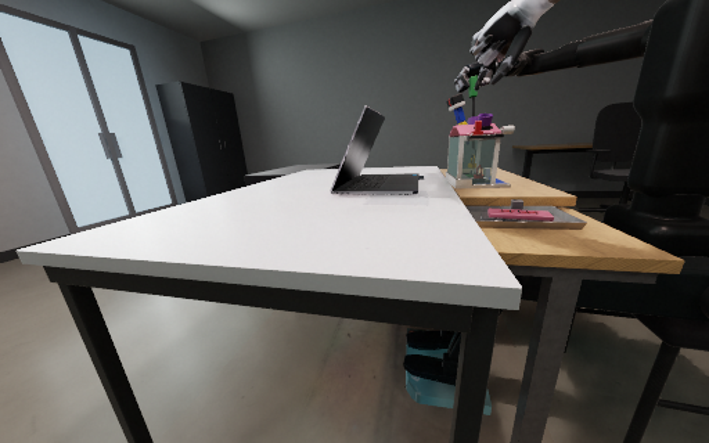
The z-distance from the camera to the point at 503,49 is 536 mm.
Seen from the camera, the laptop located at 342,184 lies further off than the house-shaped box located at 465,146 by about 132 mm.
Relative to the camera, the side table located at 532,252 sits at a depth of 389 mm.
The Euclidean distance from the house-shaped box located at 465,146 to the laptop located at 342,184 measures 385 mm.
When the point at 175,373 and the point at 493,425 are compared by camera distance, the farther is the point at 175,373.
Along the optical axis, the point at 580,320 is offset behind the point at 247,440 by 424 mm.
